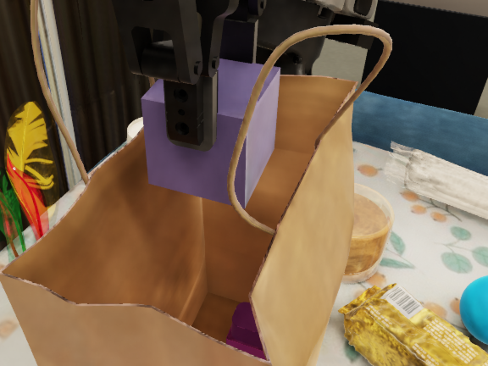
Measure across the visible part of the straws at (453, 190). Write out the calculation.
Physical size ≈ 4.5 cm
Edge pixels: (448, 204), (462, 167)
Size in pixels = √((462 - 448)² + (204 - 167)²) = 40 px
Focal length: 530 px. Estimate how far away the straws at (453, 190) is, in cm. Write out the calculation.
Depth = focal length · physical size / size in pixels = 530 · 4.5 / 40 = 59.6 cm
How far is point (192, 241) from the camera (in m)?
0.408
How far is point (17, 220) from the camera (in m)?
0.442
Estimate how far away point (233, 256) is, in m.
0.467
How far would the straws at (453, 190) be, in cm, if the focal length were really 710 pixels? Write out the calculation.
Depth = focal length · physical size / size in pixels = 710 · 4.5 / 40 = 79.9 cm
